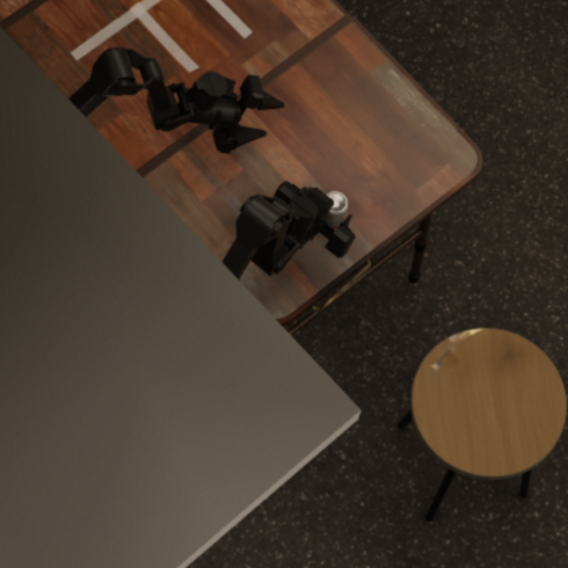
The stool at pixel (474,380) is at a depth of 15.5 feet.
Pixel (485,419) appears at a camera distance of 15.4 feet.
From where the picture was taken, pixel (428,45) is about 18.1 feet away.
